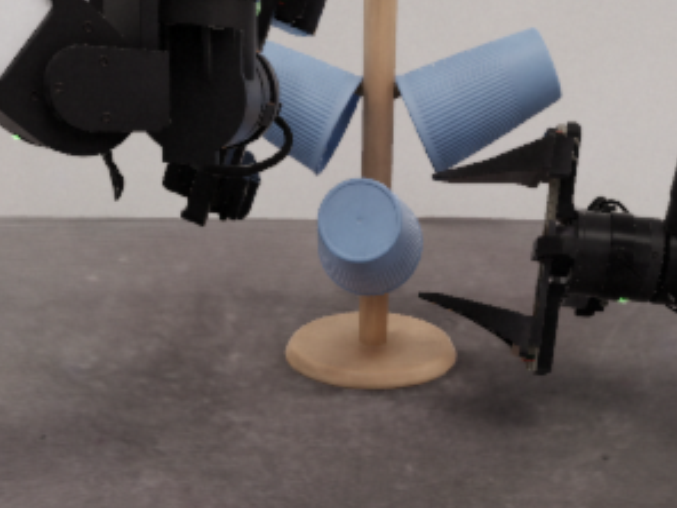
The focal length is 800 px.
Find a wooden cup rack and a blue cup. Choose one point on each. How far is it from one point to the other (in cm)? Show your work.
Wooden cup rack: at (330, 355), depth ≈ 66.3 cm
Blue cup: at (360, 245), depth ≈ 52.5 cm
Difference across the image ≈ 7.3 cm
Depth difference = 66.3 − 52.5 = 13.8 cm
Straight-line distance = √(difference across the image² + depth difference²) = √(7.3² + 13.8²) = 15.6 cm
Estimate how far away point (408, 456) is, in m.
0.544
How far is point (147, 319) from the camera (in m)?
0.769
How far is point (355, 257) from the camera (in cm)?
52.5
